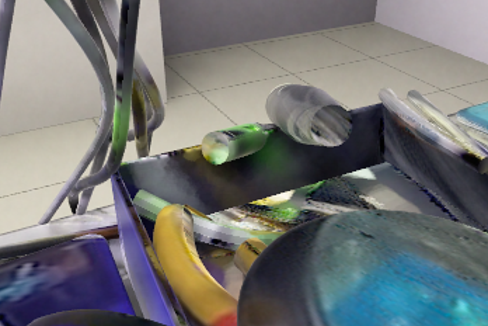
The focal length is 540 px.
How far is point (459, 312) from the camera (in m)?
0.096
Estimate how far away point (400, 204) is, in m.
0.198
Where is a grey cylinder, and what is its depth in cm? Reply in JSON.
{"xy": [319, 113], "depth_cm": 15.2}
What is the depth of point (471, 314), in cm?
9.6
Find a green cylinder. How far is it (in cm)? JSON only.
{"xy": [222, 139], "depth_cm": 18.0}
